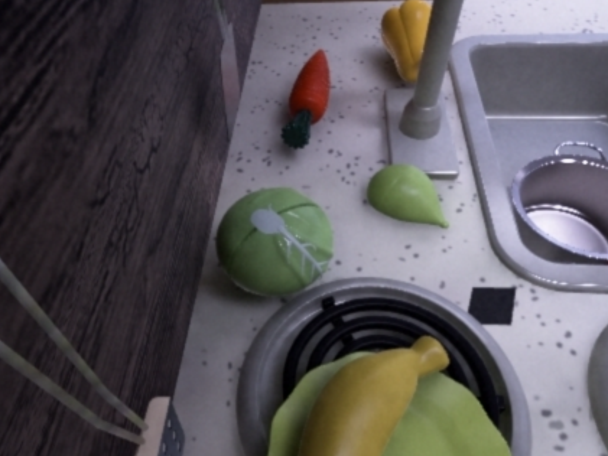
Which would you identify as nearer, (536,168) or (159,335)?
(159,335)

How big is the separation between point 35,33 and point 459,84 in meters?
0.34

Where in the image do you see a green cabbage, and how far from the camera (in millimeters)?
(288, 240), 237 millimeters

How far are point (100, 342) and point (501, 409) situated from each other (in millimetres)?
178

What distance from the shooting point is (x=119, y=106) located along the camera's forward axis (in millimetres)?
162

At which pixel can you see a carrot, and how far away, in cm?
(318,81), 35.8 cm

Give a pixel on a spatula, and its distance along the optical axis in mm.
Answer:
(224, 68), 240 mm

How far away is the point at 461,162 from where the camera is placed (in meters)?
0.34

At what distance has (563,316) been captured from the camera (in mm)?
262

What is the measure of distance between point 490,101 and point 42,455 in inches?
18.30

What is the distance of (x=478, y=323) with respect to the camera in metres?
0.25

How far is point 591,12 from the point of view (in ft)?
1.54

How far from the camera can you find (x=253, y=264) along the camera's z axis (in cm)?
23.6

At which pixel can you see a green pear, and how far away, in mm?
(393,194), 301 mm

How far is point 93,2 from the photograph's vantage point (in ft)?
0.47

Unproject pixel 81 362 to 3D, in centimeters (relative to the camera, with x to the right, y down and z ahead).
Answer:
(-5.3, 3.2, 10.4)

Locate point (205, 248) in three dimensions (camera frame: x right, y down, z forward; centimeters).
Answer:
(-6.3, 1.4, 29.0)

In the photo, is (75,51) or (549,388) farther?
(549,388)

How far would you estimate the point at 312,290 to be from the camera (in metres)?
0.26

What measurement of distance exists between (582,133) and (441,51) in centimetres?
23.6

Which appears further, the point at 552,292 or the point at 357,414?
the point at 552,292
